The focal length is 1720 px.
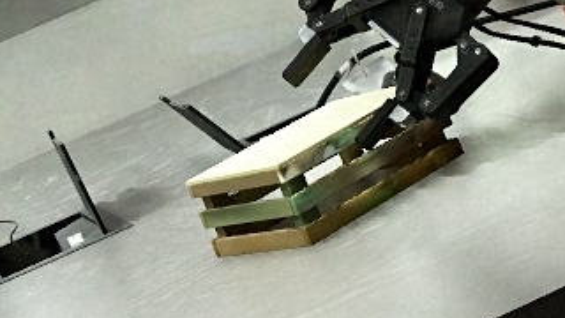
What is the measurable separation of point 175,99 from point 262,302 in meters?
1.348

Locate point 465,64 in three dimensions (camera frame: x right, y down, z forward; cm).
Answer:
(12.2, -6.3, 115.0)

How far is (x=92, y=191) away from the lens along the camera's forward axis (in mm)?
1826

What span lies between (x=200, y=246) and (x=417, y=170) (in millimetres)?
192

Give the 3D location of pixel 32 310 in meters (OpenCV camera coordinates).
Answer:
(-0.193, 0.116, 1.322)

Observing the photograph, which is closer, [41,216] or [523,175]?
[523,175]

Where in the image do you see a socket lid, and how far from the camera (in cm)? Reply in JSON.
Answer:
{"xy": [239, 147], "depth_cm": 154.5}

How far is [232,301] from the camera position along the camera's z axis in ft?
3.561

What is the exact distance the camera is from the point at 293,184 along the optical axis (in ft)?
3.755

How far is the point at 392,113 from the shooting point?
1.166 m

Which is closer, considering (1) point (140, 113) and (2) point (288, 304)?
(2) point (288, 304)

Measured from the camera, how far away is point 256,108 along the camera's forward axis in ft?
6.353

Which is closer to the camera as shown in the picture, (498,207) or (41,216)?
(498,207)

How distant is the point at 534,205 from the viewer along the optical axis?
1.012m

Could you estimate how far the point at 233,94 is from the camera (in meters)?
2.160

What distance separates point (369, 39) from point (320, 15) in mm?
932

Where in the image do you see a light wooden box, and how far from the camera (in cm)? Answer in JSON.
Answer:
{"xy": [302, 147], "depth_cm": 115.9}

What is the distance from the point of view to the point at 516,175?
1.105m

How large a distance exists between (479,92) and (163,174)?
41.1 centimetres
